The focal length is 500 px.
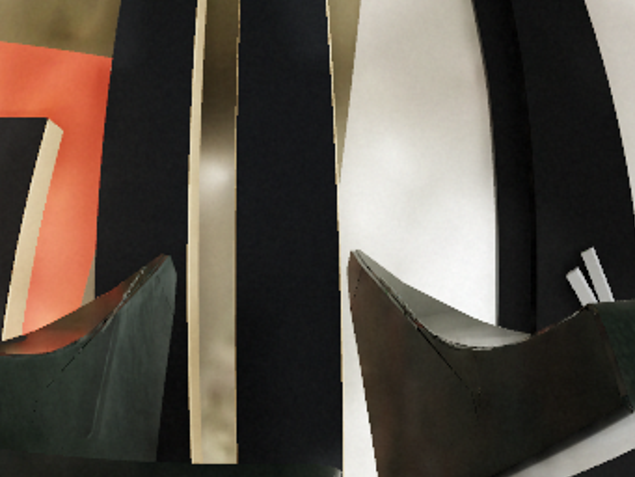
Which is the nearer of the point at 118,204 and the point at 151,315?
the point at 151,315

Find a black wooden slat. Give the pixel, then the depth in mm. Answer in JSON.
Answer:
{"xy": [295, 45], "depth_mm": 203}

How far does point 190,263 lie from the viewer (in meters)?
0.189

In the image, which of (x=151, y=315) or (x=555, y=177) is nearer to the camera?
(x=151, y=315)

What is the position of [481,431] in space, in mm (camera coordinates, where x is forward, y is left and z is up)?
(61, -22, -25)

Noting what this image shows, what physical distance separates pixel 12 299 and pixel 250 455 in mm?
120

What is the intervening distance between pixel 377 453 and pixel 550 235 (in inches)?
4.69

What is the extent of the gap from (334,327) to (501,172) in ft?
0.315

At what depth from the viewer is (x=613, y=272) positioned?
7.35 inches

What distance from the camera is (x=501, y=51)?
0.702 ft

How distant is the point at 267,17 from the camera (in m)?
0.207

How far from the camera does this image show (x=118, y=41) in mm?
206

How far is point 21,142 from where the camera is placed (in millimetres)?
197

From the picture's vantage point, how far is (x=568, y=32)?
0.210 meters

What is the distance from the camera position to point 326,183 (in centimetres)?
19.1

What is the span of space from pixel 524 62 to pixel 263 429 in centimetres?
19.0

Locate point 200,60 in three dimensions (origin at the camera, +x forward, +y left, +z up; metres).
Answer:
(0.214, 0.052, 0.081)

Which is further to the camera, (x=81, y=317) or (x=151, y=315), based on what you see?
(x=151, y=315)
